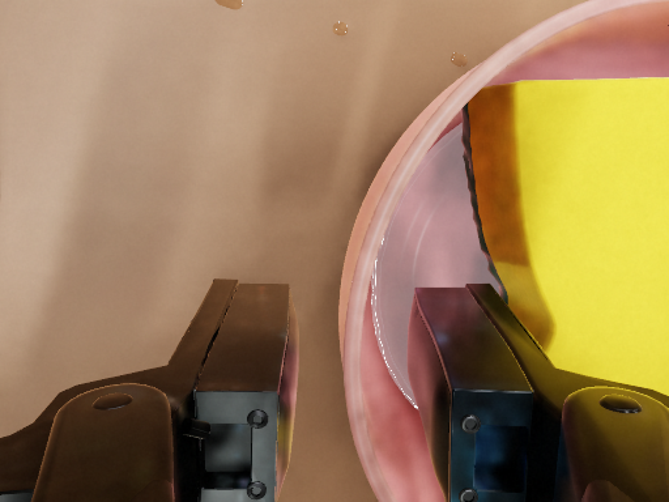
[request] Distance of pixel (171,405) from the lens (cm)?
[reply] 7.9 centimetres
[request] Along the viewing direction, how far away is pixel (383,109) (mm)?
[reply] 167 millimetres
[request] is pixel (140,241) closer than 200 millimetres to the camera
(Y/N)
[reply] Y
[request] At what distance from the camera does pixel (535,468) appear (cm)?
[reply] 8.4 centimetres
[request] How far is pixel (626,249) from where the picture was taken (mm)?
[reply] 125 millimetres
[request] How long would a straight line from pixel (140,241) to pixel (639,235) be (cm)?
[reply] 11.2 centimetres
